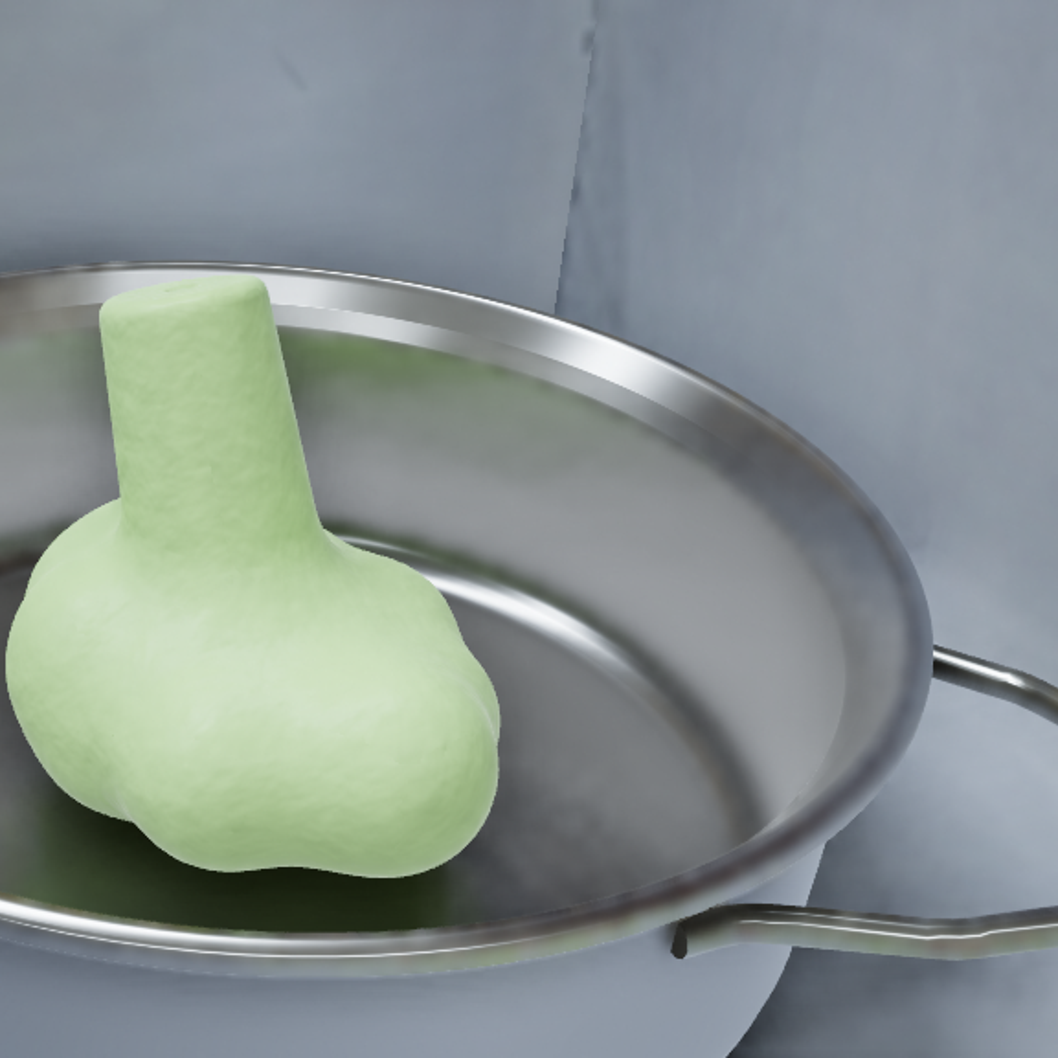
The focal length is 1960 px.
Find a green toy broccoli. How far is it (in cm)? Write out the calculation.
Pixel: (267, 658)
Edge pixels: (20, 727), (344, 541)
Apparent size = sqrt((344 - 20)^2 + (727 - 541)^2) = 374 px
Actual size ≈ 2.8 cm
Distance from the camera = focal length * actual size / apparent size = 1960 * 2.8 / 374 = 14.7 cm
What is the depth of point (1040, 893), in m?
0.154
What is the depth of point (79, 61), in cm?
19.1
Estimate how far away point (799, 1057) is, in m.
0.137
